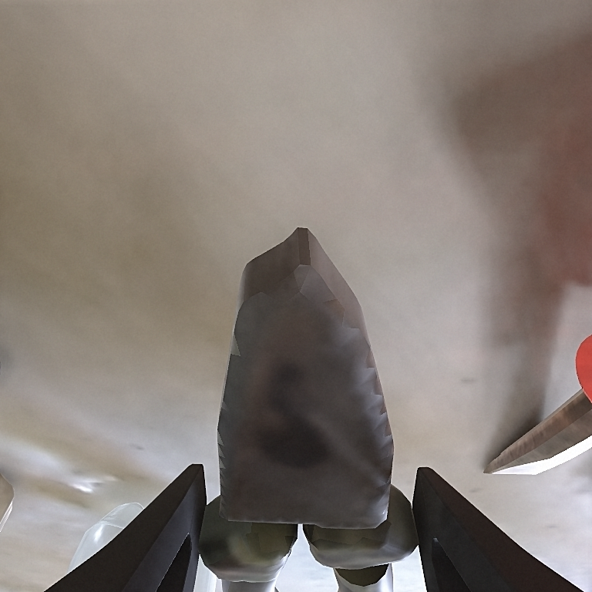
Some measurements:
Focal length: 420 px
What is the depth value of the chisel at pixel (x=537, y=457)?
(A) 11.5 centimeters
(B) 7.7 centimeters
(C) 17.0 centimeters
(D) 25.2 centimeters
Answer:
(C) 17.0 centimeters
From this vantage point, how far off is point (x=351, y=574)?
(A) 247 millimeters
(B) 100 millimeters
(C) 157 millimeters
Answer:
(B) 100 millimeters
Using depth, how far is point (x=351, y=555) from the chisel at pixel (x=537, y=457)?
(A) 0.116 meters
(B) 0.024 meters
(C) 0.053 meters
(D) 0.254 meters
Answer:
(A) 0.116 meters
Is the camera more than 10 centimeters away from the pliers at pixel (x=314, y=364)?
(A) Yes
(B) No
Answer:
(B) No
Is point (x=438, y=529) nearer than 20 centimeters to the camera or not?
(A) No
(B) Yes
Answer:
(B) Yes
